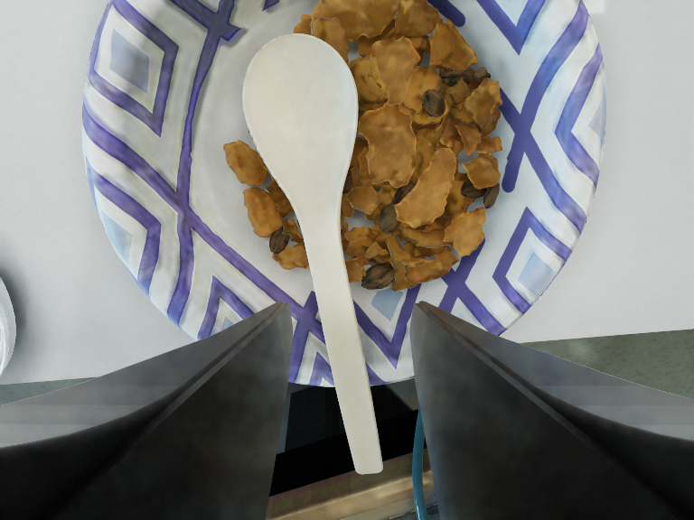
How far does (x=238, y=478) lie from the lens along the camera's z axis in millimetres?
64

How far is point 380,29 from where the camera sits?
142mm

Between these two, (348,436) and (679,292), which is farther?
(679,292)

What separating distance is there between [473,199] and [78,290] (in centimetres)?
15.8

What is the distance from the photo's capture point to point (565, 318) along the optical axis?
19.7 centimetres

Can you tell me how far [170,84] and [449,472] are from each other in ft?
0.417

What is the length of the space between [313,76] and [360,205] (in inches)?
1.75

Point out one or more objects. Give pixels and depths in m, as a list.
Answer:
- bran flake [394,131]: 0.150 m
- white spoon [307,84]: 0.146 m

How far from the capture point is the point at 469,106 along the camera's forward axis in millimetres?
146

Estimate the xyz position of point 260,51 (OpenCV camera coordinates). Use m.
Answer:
(-0.026, -0.063, 0.140)

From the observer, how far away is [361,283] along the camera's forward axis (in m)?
0.183

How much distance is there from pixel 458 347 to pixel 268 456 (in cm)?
4.2

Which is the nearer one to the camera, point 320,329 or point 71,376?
point 320,329

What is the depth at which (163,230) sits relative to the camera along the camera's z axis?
0.145 m

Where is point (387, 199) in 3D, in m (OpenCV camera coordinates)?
(0.014, -0.021, 0.163)

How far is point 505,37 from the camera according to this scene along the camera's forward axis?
0.443 feet

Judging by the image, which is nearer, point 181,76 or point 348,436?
point 181,76

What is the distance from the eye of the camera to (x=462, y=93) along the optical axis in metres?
0.147
